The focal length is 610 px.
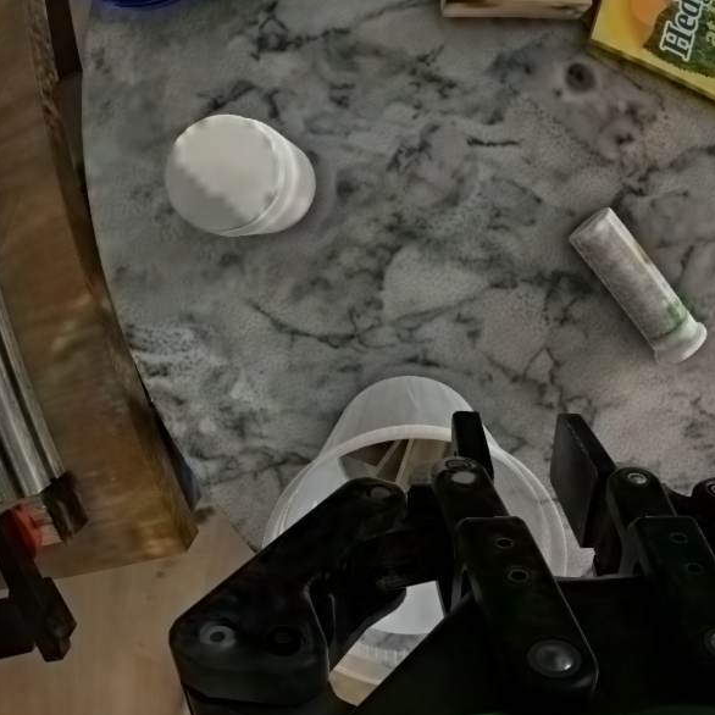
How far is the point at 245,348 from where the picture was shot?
34.3 centimetres

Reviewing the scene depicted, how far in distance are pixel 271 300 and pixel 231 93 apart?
0.119 metres

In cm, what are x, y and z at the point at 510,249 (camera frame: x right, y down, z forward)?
(8.2, -6.0, 32.2)

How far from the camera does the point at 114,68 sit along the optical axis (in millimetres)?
312

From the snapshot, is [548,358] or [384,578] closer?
[384,578]

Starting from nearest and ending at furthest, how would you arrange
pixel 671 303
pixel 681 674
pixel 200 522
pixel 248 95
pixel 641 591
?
1. pixel 681 674
2. pixel 641 591
3. pixel 671 303
4. pixel 248 95
5. pixel 200 522

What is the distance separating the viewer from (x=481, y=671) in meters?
0.073

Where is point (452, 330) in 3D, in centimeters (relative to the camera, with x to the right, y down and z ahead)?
(5.2, -1.5, 33.4)

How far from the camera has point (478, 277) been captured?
1.071 feet

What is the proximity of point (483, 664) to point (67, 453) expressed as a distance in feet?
1.273

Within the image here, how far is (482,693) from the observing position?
69mm

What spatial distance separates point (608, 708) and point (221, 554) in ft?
4.085

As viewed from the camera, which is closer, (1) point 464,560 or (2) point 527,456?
(1) point 464,560

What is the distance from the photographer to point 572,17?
0.287m

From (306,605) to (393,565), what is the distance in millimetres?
36

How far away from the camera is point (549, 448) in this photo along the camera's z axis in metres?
0.345

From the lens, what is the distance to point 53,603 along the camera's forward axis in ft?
1.166
